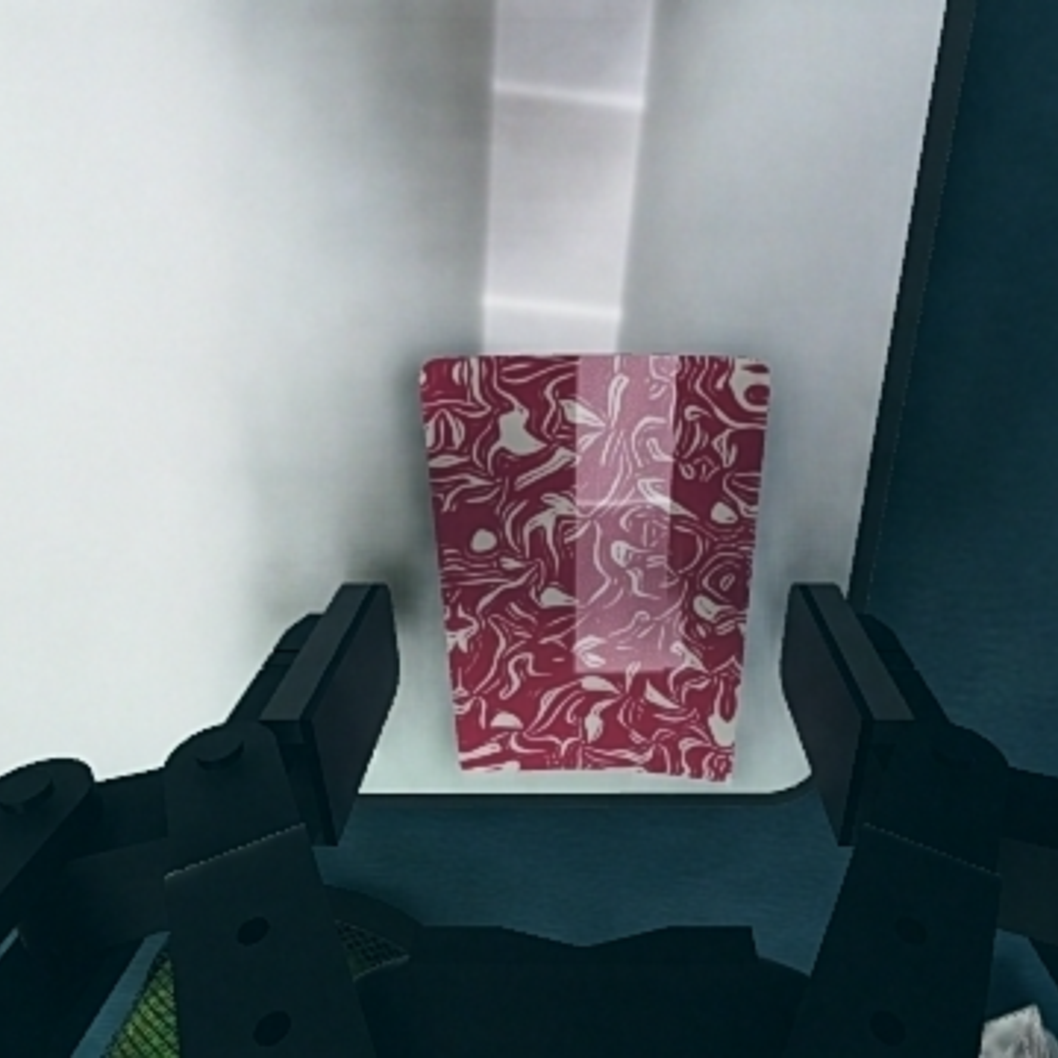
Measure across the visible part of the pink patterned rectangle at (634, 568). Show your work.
True size: about 5.6 cm
Opposite edges: (441, 568), (752, 568)
Size in the image = 752 - 441 = 311 px
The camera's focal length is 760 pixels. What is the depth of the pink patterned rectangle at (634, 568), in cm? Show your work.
Distance from the camera = focal length * true size / size in the image = 760 * 5.6 / 311 = 13.7 cm
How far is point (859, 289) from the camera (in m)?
0.120
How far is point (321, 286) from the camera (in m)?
0.120
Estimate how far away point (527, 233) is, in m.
0.116
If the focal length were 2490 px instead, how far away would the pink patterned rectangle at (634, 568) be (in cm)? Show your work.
Distance from the camera = focal length * true size / size in the image = 2490 * 5.6 / 311 = 44.8 cm
